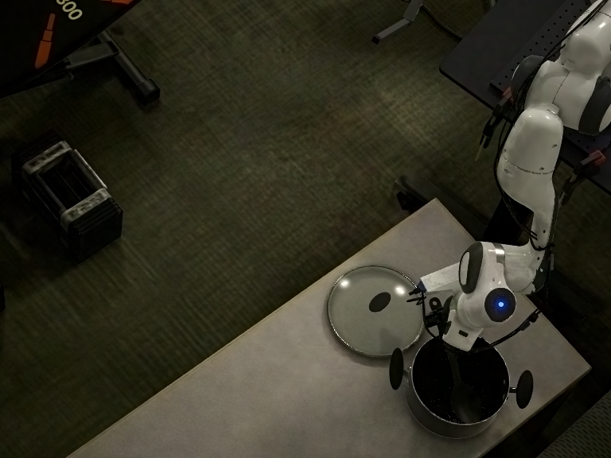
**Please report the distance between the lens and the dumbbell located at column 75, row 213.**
Roughly 4.17 meters

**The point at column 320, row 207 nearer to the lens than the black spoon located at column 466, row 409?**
No

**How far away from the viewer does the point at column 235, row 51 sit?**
Roughly 4.65 meters

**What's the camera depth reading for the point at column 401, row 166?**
Roughly 4.55 meters

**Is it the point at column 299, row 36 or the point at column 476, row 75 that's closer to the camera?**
The point at column 476, row 75

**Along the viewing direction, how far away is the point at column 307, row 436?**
Roughly 3.68 meters

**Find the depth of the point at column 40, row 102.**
Roughly 4.50 meters

